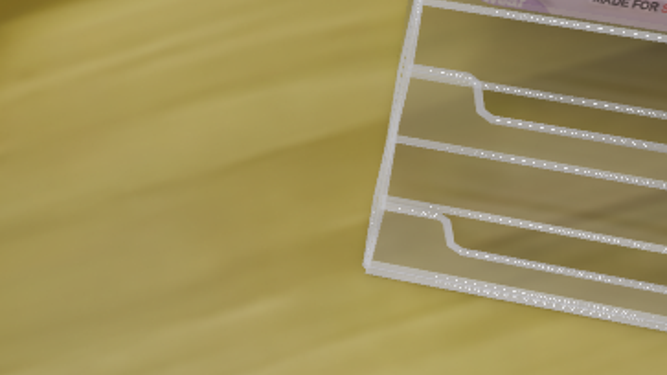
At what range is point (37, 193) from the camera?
0.256 metres

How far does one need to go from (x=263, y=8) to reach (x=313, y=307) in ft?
0.271

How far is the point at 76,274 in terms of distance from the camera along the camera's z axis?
25.0cm

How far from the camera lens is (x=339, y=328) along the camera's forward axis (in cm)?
25.1

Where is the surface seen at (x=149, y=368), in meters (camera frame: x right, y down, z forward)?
(-0.044, 0.044, 0.245)

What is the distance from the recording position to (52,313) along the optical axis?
0.247 meters

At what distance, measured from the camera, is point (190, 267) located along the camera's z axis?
0.253m

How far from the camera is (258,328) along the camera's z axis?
24.9 centimetres

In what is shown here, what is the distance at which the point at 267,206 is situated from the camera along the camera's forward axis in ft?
0.849

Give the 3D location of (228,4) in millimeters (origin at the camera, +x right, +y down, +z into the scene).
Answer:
(-29, -50, 275)

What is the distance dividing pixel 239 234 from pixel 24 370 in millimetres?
62

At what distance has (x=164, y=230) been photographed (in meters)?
0.255

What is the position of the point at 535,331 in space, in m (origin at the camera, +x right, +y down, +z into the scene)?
(0.047, 0.034, 0.254)

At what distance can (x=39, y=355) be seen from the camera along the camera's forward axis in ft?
0.800
